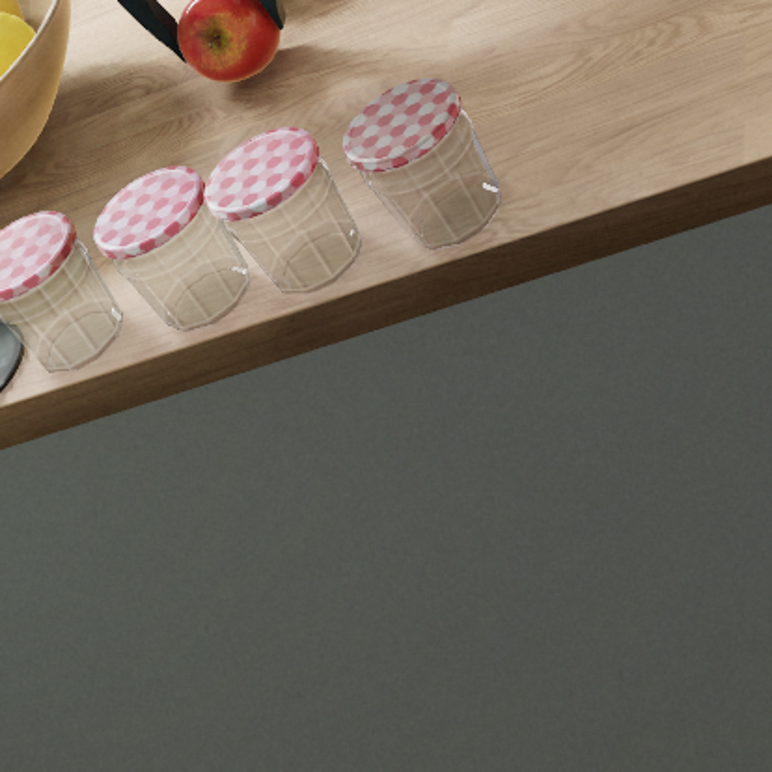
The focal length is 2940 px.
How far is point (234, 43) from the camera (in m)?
2.320
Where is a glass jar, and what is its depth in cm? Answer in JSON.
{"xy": [441, 189], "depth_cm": 201.4}
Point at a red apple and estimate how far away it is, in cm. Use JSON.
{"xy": [213, 23], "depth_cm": 232.3}
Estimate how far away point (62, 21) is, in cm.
237.8
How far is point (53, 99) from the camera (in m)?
2.423
